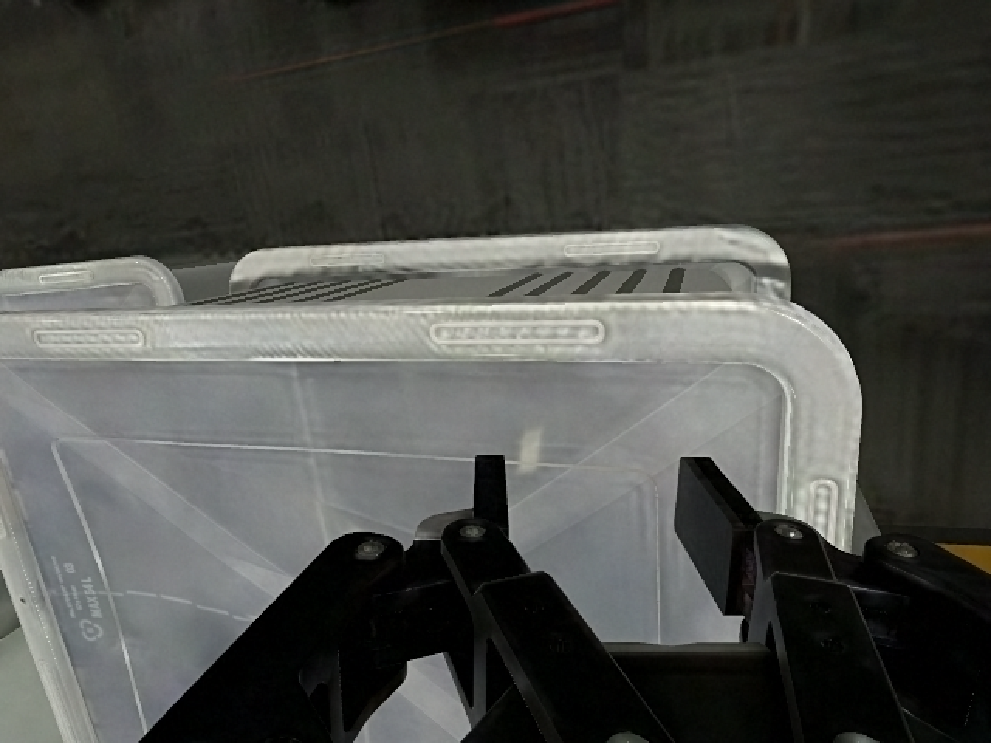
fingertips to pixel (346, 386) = 22 centimeters.
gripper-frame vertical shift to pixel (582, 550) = Down: 11 centimeters.
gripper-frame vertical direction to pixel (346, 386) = It's down.
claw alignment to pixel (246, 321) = Left: 16 centimeters, then up: 1 centimeter.
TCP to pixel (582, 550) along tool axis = 15 centimeters.
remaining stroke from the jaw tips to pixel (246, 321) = 20 centimeters.
